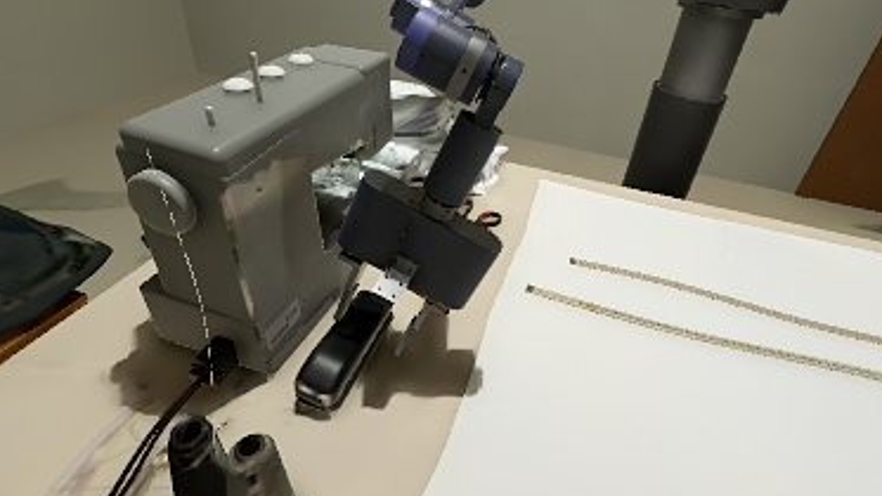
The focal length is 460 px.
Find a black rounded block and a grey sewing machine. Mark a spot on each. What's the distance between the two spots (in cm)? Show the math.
Black rounded block: pixel (327, 364), depth ≈ 49.4 cm
Grey sewing machine: pixel (277, 227), depth ≈ 47.6 cm
Offset across the image ≈ 15.4 cm
Depth offset = 49.4 − 47.6 = 1.8 cm
Total distance = √(offset across the image² + depth offset²) = √(15.4² + 1.8²) = 15.5 cm
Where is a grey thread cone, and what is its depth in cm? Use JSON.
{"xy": [261, 494], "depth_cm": 35.7}
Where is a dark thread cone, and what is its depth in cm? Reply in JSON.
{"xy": [192, 494], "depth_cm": 35.9}
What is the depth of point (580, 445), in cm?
49.2
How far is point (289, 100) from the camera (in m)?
0.479
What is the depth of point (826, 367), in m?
0.613
